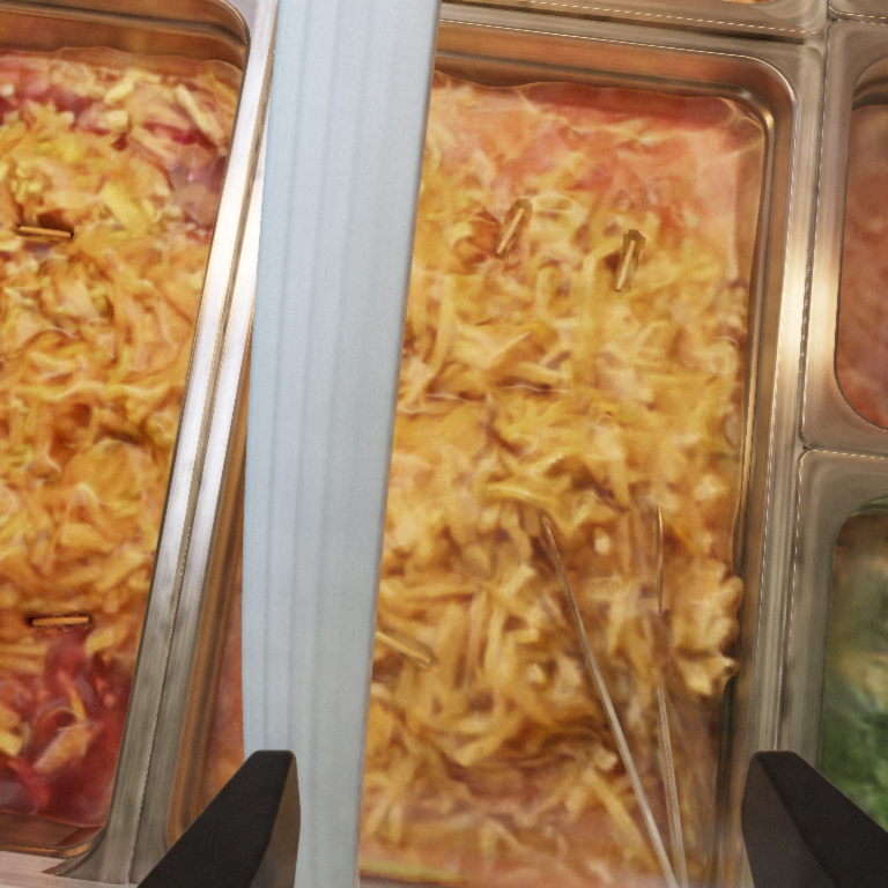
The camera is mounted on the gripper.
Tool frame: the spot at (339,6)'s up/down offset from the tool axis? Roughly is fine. 7 centimeters up
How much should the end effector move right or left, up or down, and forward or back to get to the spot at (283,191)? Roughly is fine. 4 centimeters to the left; 4 centimeters up; 11 centimeters forward
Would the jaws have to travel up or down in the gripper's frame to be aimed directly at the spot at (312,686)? down
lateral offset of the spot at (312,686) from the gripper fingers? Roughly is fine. 4 centimeters to the left
